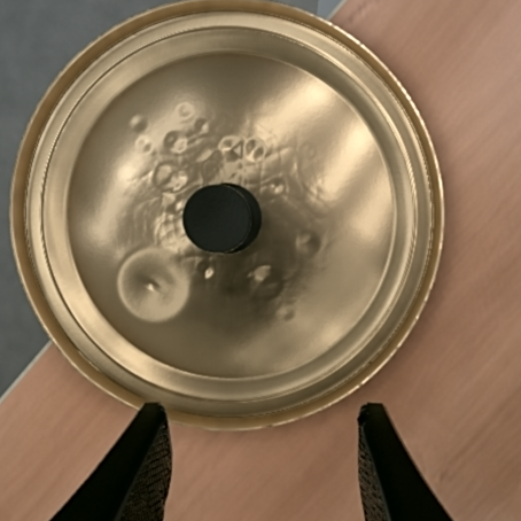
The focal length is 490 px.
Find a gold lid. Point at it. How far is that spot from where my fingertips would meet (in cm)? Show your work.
Where the fingertips would meet: at (265, 427), depth ≈ 13.1 cm
Gold lid: at (181, 208), depth ≈ 18.9 cm
Ahead = object depth - fingertip depth = 18.9 - 13.1 = 5.8 cm
Right of the fingertips ≈ -3.6 cm
Down from the fingertips ≈ -6.3 cm
Total distance = sqrt(ahead^2 + right^2 + down^2) = sqrt(5.8^2 + (-3.6)^2 + (-6.3)^2) = 9.3 cm
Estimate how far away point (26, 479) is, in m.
0.21
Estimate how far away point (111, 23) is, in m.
0.91
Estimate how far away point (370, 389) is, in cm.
20.4
